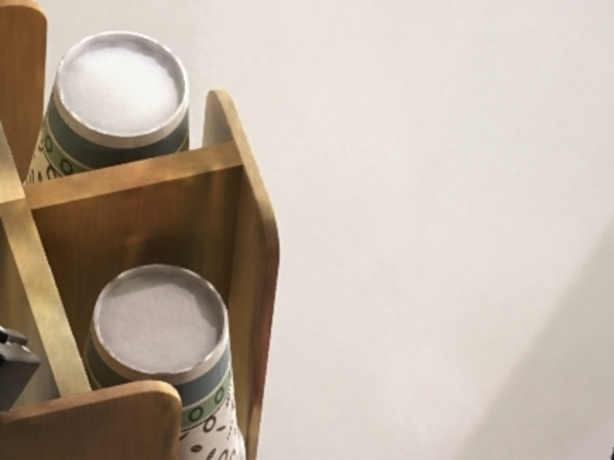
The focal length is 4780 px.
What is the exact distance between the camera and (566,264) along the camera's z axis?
2.683 metres

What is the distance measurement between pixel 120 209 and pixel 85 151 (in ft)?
0.116

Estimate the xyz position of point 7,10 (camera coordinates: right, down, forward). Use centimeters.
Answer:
(-13.6, -10.0, 217.8)

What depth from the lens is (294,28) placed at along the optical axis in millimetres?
2764

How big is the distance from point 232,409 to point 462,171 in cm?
57.6

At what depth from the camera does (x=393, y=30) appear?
2769mm

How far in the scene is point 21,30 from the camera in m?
2.194

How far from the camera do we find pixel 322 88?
2741 mm

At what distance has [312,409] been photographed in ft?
8.578

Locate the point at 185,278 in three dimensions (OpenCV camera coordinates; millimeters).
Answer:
(-54, 22, 2136)

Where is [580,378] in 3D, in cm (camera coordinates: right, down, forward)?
(15.1, 8.2, 263.9)

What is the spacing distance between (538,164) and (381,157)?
0.293 feet

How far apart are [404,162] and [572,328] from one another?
0.142 meters

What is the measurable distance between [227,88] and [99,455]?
672mm

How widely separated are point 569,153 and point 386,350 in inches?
6.92

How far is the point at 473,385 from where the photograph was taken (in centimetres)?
263.2

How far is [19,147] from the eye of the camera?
2268 millimetres

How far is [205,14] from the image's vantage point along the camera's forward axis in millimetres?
2766
